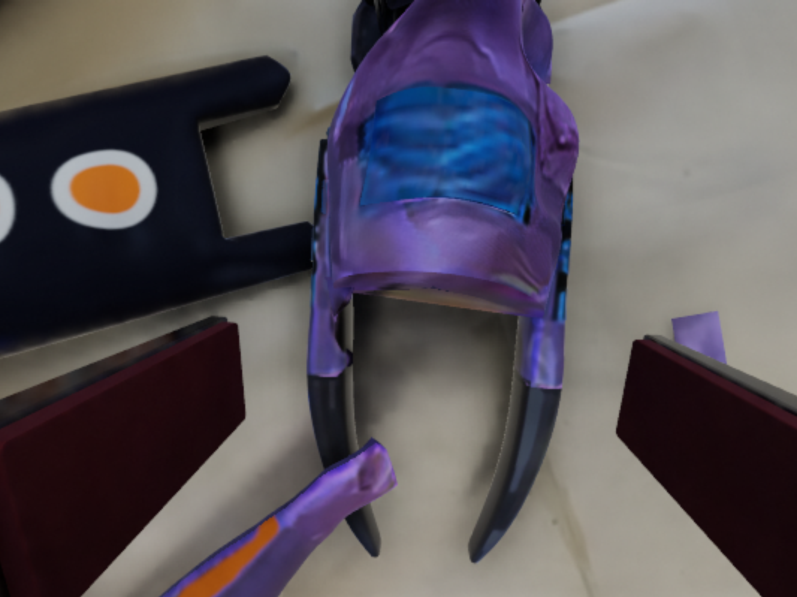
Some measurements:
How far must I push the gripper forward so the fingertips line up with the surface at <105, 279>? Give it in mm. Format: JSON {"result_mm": 21}
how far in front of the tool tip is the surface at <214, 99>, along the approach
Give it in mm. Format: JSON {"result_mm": 38}
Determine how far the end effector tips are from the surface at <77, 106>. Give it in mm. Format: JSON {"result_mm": 126}
